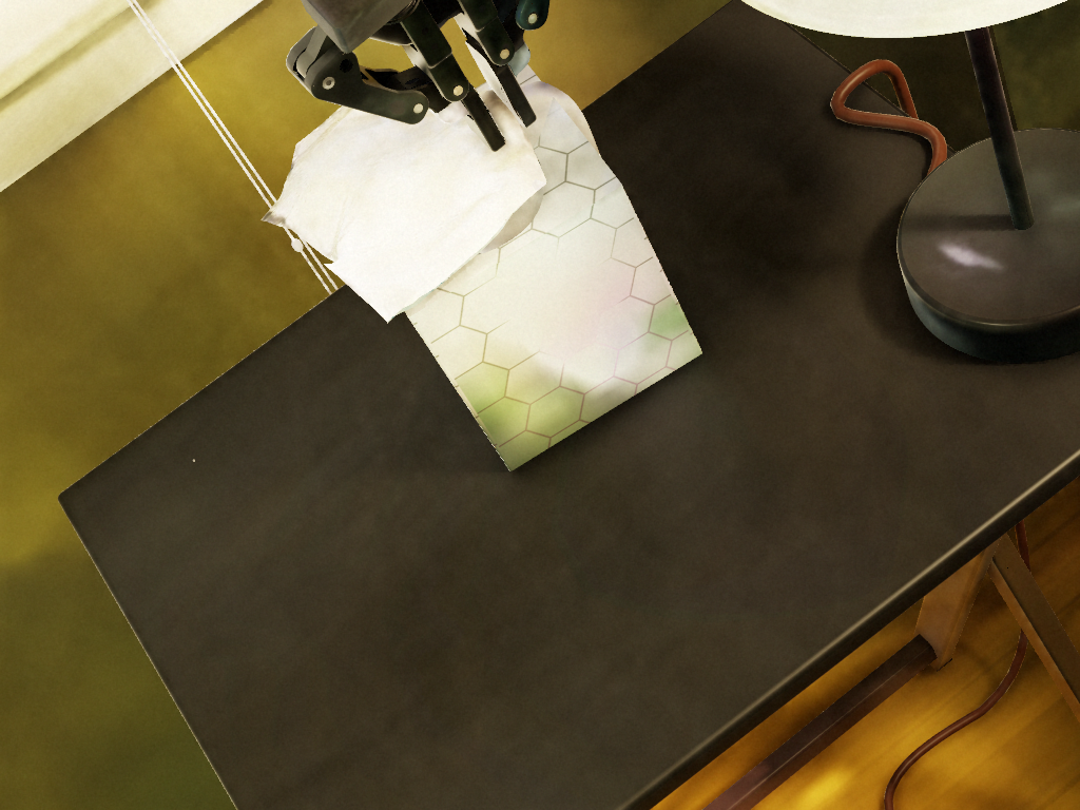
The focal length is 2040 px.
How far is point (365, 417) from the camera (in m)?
1.046
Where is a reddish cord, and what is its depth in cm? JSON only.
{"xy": [863, 118], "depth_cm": 103.9}
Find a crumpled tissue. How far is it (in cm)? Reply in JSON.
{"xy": [354, 197], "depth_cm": 92.6}
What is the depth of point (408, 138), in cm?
93.5
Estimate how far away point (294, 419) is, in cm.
106.3
